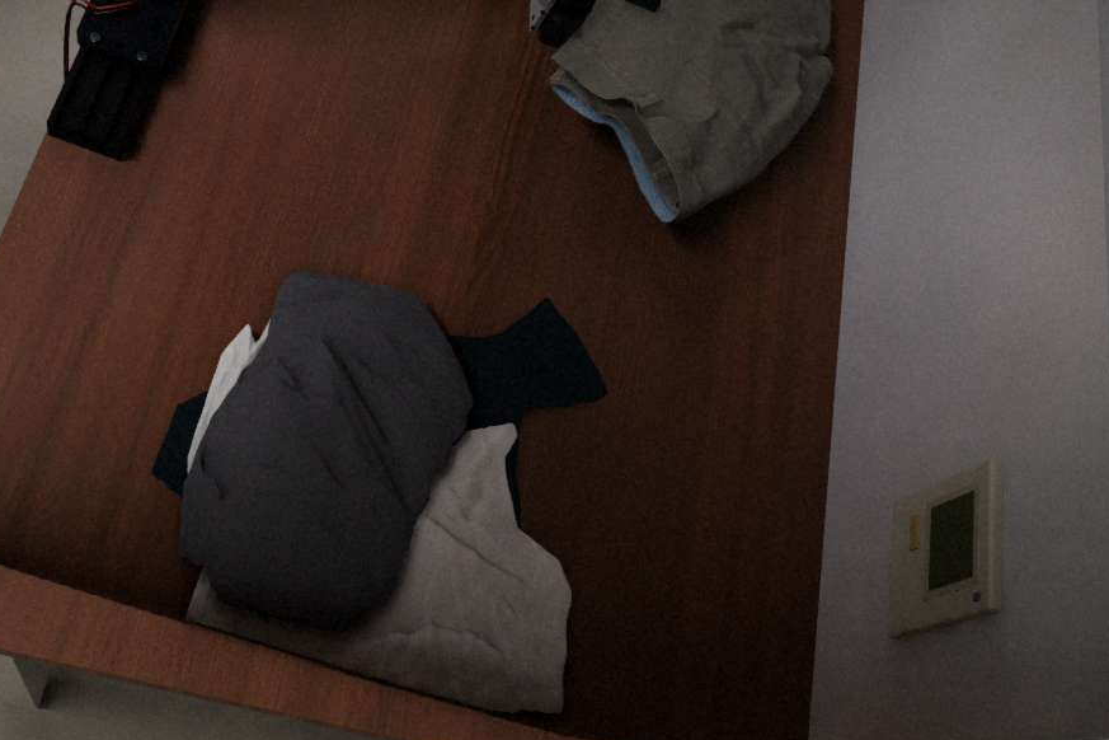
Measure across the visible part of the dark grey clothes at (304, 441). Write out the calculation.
True span ≈ 18.8 cm
Edge pixels: (221, 403), (429, 499)
Span in the image = √((429 − 221)² + (499 − 403)²) = 229 px
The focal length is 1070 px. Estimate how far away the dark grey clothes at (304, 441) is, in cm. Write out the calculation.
Distance from the camera = focal length × true span / span in the image = 1070 × 18.8 / 229 = 87.8 cm
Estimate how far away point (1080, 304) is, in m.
0.846
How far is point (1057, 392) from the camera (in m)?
0.841
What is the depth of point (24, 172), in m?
1.643
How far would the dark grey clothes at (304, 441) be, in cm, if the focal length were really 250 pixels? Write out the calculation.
Distance from the camera = focal length × true span / span in the image = 250 × 18.8 / 229 = 20.5 cm
